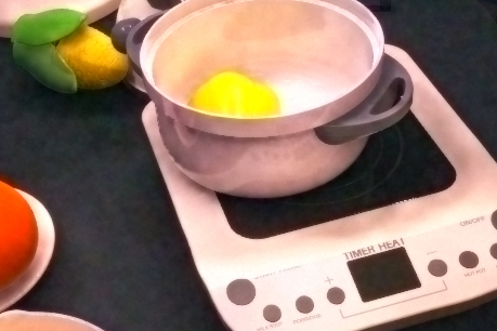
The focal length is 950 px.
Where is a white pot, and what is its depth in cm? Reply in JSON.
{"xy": [269, 21], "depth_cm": 50.6}
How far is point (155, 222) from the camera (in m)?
0.505
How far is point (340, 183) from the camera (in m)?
0.459
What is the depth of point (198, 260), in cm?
43.3
